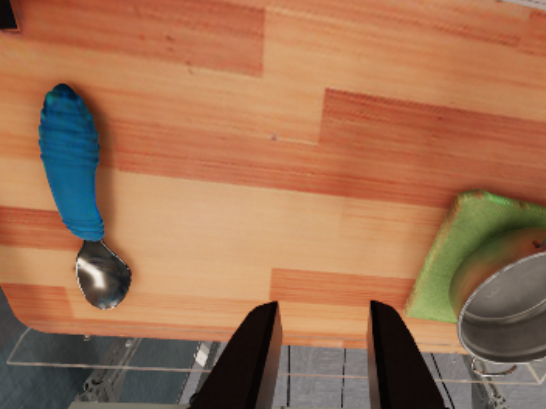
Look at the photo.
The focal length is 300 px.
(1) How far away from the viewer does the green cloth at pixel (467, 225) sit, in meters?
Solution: I'd estimate 0.166 m.
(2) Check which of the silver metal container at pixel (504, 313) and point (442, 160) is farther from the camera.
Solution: That's the silver metal container at pixel (504, 313).
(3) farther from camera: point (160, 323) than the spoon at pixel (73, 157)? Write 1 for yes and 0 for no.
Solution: 1
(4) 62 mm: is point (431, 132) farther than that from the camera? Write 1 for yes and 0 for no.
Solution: 1
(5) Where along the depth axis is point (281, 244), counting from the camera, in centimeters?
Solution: Looks like 20.2 cm.
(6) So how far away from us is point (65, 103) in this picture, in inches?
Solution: It's about 6.5 in away.
